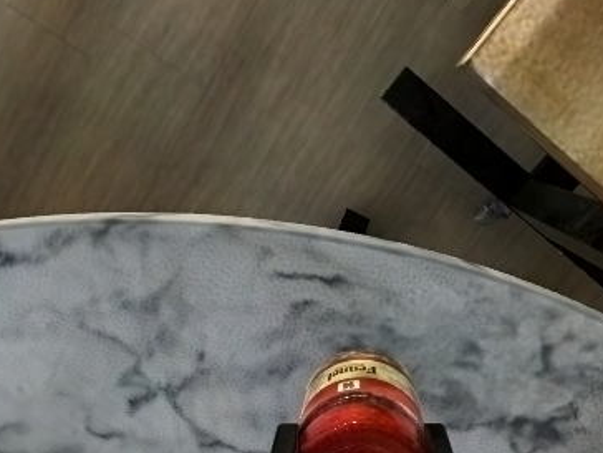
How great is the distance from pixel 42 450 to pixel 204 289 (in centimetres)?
11.7

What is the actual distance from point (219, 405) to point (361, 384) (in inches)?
4.04

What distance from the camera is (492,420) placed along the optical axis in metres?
0.241

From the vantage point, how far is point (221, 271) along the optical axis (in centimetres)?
23.6

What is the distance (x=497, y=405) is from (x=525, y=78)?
15.5cm

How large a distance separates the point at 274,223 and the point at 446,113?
648mm

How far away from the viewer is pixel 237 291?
0.777ft

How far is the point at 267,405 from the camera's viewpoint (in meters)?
0.247

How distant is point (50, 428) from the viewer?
0.256 metres

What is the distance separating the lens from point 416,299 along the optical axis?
232 mm

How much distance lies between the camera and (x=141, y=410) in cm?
25.2

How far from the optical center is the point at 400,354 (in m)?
0.238

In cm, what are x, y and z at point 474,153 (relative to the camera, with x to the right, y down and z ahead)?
(28.2, -11.5, 82.5)

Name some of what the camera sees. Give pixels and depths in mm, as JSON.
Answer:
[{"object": "red jar", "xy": [385, 377], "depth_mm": 178}]

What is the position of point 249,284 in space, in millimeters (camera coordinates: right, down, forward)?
(-22, 27, 236)
